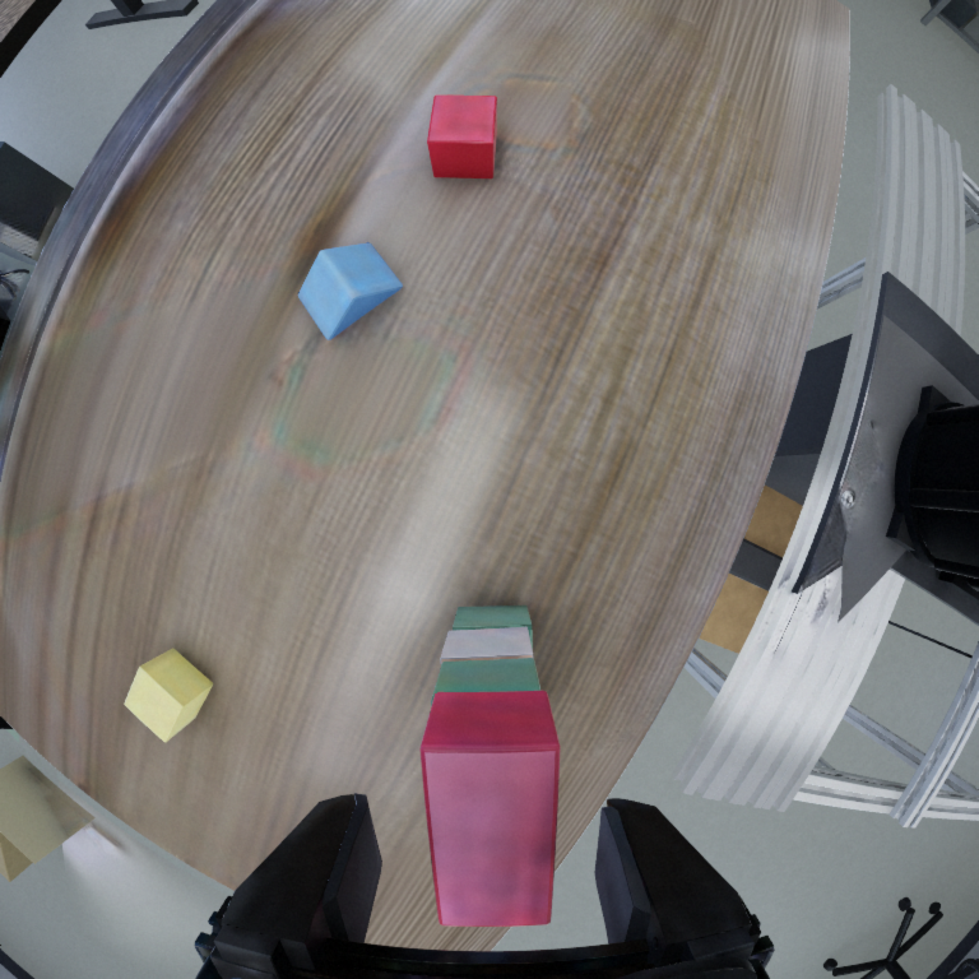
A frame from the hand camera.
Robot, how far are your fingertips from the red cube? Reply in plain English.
About 9.7in straight-line.

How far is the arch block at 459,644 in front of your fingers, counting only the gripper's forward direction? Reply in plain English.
The arch block at 459,644: 2.7in.

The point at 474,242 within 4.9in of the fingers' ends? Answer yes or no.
No

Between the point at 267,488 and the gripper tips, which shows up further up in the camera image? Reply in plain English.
The point at 267,488 is further up in the camera image.

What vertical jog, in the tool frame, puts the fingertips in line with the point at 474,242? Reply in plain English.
Shift 7.5in up.

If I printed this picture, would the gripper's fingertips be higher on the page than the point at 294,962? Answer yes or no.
Yes.

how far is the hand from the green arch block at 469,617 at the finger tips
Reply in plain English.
The gap is 4.0in.

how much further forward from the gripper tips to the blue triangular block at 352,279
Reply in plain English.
3.8in in the pointing direction.

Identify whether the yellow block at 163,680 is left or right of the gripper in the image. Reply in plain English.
Left, that's it.

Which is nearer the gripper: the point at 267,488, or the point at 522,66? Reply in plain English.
The point at 267,488 sits closer.

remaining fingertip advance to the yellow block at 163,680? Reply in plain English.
3.5in in the pointing direction.

